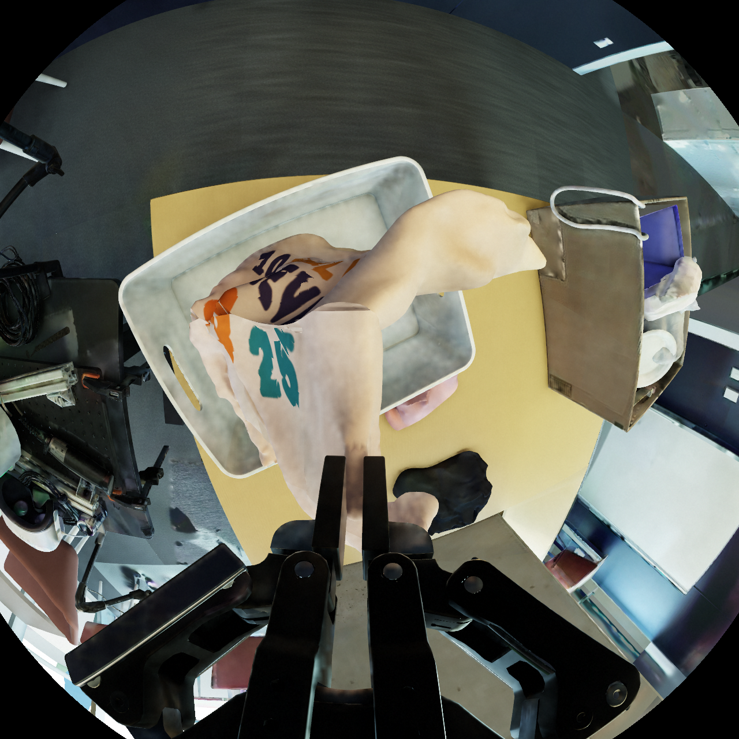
<question>Estimate the camera's range to the blue open container at <662, 237>.
[a] 6.3 inches
[b] 16.1 inches
[c] 10.1 inches</question>
<answer>b</answer>
<question>From the camera's point of view, is the light pink shirt at <284, 332> more than 12 inches away?
[a] No
[b] Yes</question>
<answer>a</answer>
<question>Estimate, in the real 3D scene, the distance from the blue open container at <662, 237> to the white plastic bag at <673, 294>.
[a] 5.3 inches
[b] 7.9 inches
[c] 11.6 inches
[d] 3.6 inches</question>
<answer>b</answer>
<question>Compare the depth of the white plastic bag at <673, 294> and the point at <329, 609>; which is closer to the camera?
[a] the point at <329, 609>
[b] the white plastic bag at <673, 294></question>
<answer>a</answer>
<question>Can you tell how far the black cable coil at <31, 326> is from the camera?
[a] 52.5 inches
[b] 24.7 inches
[c] 111.8 inches
[d] 11.6 inches</question>
<answer>d</answer>
<question>How far away from the viewer does the point at <538, 174> sit?
[a] 50.3 inches
[b] 28.1 inches
[c] 160.9 inches
[d] 89.9 inches</question>
<answer>a</answer>
<question>At what distance from the camera does the point at <127, 233> appear?
[a] 153.0 inches
[b] 15.8 inches
[c] 71.8 inches
[d] 33.7 inches</question>
<answer>d</answer>
